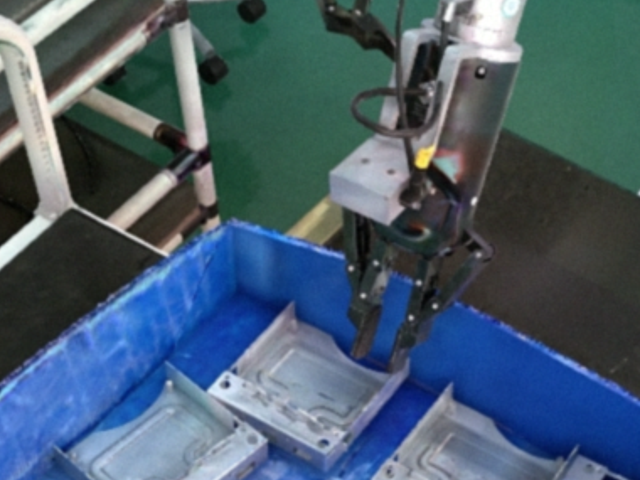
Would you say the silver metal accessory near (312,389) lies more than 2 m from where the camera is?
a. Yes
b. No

b. No

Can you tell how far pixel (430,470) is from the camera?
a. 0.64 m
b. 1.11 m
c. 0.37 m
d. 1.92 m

b. 1.11 m

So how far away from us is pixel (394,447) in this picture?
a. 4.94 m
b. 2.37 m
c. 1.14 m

c. 1.14 m

